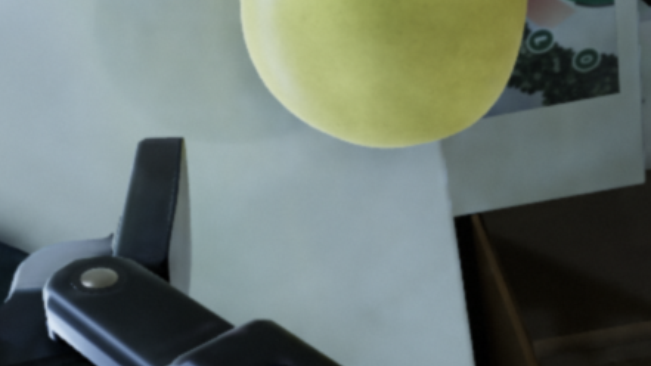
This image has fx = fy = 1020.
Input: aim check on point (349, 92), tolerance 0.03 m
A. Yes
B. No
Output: A
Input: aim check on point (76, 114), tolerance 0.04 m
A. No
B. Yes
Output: A
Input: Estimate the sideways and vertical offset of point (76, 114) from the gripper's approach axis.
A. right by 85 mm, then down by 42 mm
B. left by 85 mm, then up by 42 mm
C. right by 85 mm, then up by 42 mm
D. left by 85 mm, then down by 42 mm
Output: D
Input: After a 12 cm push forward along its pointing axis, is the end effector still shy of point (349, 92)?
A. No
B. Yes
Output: A
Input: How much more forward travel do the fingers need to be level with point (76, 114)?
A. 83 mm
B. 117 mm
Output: B
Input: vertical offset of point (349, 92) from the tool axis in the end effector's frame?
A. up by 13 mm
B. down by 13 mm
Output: B
